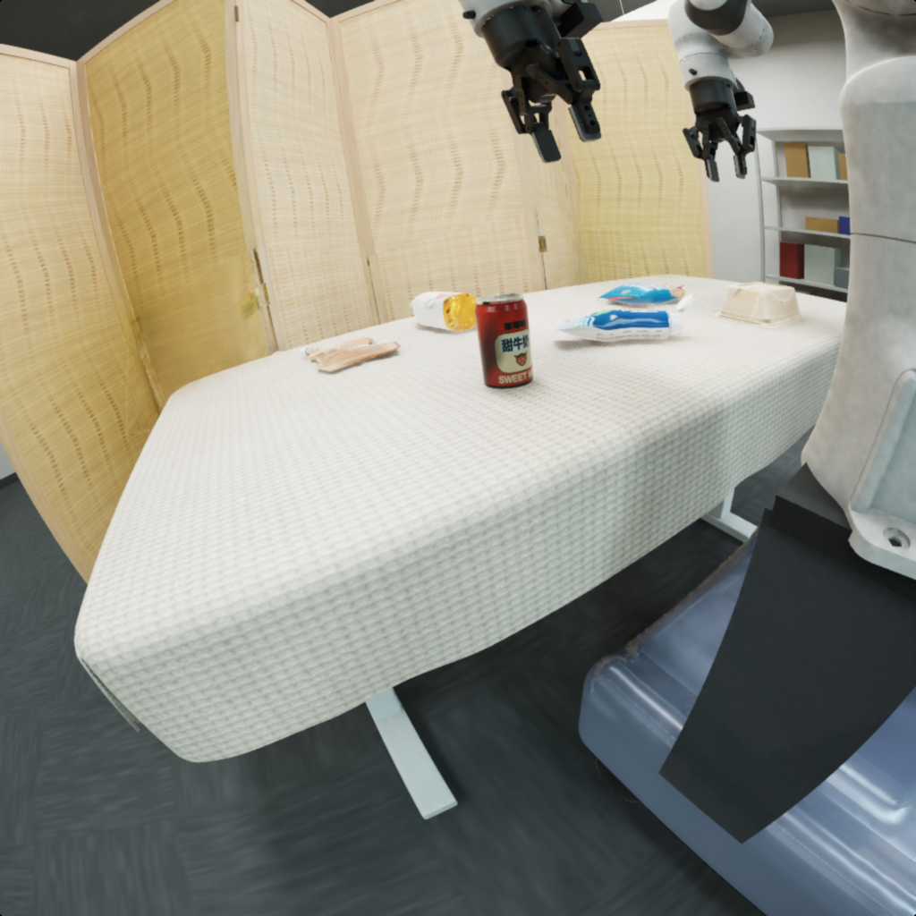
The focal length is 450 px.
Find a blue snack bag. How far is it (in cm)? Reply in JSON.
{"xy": [630, 293], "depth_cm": 76.1}
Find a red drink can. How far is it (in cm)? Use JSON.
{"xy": [511, 343], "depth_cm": 41.2}
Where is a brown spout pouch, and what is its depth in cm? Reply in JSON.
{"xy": [358, 347], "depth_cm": 68.3}
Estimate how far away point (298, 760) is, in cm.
75.7
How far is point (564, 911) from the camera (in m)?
0.436
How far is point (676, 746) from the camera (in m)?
0.346
